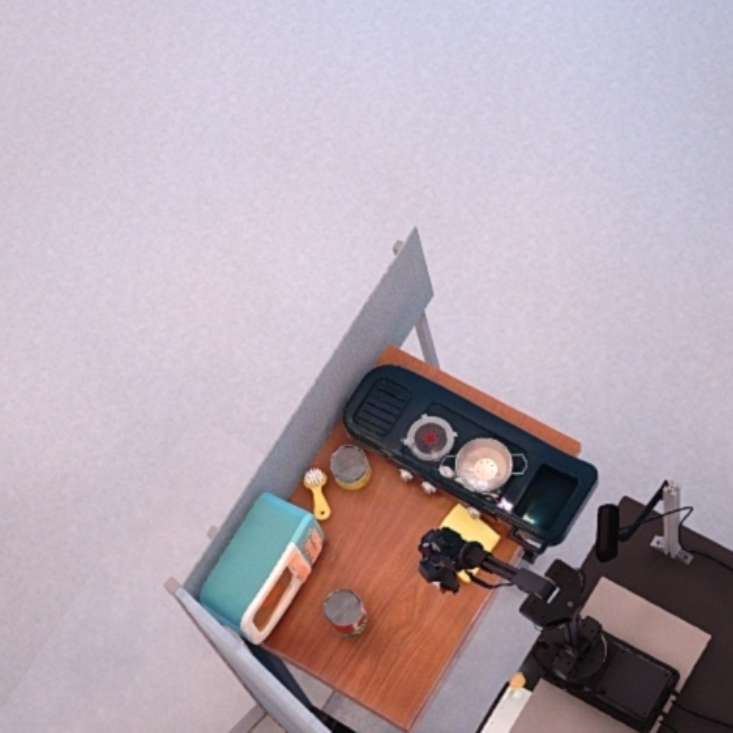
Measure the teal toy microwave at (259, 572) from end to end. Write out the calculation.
Physical size ≈ 24.1 cm
Endpoints: (226, 626), (300, 508)
Size in pixels = √((300 - 226)² + (626 - 508)²) = 139 px
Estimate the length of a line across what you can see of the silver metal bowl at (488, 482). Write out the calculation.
Physical size ≈ 9.5 cm
Endpoints: (464, 444), (506, 480)
Size in pixels = √((506 - 464)² + (480 - 444)²) = 55 px
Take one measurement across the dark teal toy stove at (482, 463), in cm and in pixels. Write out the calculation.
Physical size ≈ 45.6 cm
Endpoints: (354, 393), (578, 517)
Size in pixels = √((578 - 354)² + (517 - 393)²) = 256 px
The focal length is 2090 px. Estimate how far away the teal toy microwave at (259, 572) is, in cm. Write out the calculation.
Depth = focal length · physical size / size in pixels = 2090 · 24.1 / 139 = 362.4 cm
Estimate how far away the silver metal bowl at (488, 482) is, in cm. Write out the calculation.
Depth = focal length · physical size / size in pixels = 2090 · 9.5 / 55 = 361.0 cm
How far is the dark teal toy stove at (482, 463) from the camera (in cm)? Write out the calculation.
Depth = focal length · physical size / size in pixels = 2090 · 45.6 / 256 = 372.3 cm
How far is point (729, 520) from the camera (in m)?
4.29
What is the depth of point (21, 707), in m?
4.48
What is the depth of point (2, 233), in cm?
493.4
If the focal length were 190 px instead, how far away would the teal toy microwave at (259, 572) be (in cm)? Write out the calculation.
Depth = focal length · physical size / size in pixels = 190 · 24.1 / 139 = 32.9 cm
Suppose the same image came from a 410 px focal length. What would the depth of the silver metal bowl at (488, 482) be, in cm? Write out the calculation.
Depth = focal length · physical size / size in pixels = 410 · 9.5 / 55 = 70.8 cm
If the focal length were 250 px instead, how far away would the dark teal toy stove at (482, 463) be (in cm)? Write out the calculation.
Depth = focal length · physical size / size in pixels = 250 · 45.6 / 256 = 44.5 cm
